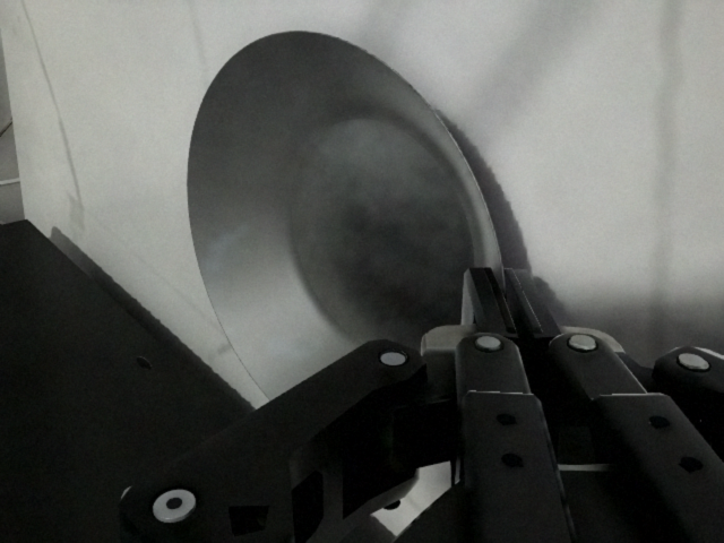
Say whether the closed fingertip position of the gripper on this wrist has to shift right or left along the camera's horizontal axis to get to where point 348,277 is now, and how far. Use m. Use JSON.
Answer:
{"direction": "left", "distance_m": 0.038}

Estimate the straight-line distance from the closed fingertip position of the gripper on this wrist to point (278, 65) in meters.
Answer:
0.093

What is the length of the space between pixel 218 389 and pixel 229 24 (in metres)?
0.176

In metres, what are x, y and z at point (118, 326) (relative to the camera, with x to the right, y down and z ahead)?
(-0.122, 0.028, 0.332)

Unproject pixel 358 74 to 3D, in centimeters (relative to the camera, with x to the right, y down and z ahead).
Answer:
(-0.1, -5.3, 17.9)

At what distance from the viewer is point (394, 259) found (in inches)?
8.28

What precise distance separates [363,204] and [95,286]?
0.683 ft

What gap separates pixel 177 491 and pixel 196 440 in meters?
0.202

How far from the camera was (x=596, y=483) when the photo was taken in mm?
94

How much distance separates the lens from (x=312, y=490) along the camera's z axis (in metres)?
0.107

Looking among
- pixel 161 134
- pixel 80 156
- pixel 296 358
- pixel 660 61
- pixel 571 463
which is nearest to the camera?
pixel 571 463

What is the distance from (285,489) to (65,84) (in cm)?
33.4

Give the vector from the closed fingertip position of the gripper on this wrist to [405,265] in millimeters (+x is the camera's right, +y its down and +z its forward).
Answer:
(-20, -10, 38)

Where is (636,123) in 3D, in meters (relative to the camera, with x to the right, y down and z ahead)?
(0.062, -0.033, 0.149)

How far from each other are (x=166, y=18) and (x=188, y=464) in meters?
0.228

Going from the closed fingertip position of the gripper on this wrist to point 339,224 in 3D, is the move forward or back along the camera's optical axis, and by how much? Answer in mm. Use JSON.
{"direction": "forward", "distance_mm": 54}

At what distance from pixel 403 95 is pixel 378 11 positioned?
40 mm

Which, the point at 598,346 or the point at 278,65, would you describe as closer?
the point at 598,346

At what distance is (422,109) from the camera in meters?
0.160

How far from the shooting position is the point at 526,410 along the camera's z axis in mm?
97

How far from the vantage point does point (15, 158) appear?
443mm

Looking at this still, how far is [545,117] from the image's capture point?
0.164m

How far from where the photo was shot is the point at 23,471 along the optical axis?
0.249 meters

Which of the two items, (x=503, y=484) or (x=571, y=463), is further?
(x=571, y=463)

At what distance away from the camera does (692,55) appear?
137mm

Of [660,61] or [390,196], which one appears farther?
[390,196]

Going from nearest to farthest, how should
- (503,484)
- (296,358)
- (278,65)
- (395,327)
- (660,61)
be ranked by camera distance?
(503,484)
(660,61)
(278,65)
(395,327)
(296,358)
